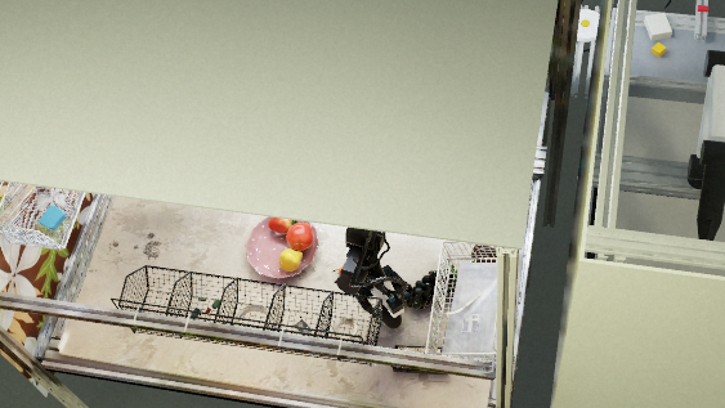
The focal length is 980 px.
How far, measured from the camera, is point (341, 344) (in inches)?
79.50

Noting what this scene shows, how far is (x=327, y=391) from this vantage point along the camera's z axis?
2387 mm

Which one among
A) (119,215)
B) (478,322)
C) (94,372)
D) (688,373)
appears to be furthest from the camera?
(119,215)

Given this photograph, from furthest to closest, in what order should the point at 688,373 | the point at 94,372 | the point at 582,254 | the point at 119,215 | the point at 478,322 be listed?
the point at 119,215 → the point at 94,372 → the point at 478,322 → the point at 688,373 → the point at 582,254

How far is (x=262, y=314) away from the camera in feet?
8.24

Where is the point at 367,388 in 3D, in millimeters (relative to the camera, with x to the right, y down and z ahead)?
(13, 445, 2381)

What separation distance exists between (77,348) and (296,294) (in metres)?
0.57

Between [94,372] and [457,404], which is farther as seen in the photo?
[94,372]

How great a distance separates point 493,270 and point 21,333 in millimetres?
1222

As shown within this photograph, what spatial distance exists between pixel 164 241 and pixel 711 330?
1559 millimetres

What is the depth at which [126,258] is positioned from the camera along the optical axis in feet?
8.66

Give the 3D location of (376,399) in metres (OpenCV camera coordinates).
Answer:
(0.034, 0.470, 2.363)

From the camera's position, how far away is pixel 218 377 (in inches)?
95.96

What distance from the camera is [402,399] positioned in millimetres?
2356

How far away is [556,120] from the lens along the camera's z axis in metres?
2.87

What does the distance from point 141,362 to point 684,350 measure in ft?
4.58

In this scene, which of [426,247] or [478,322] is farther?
[426,247]

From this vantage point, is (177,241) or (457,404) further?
(177,241)

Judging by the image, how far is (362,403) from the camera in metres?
2.36

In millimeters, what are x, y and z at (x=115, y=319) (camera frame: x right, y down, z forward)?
(-523, 246, 2108)

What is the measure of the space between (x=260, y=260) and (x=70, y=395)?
68.4 cm

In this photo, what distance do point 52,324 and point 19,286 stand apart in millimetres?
166

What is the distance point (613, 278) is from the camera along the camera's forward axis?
4.782 feet
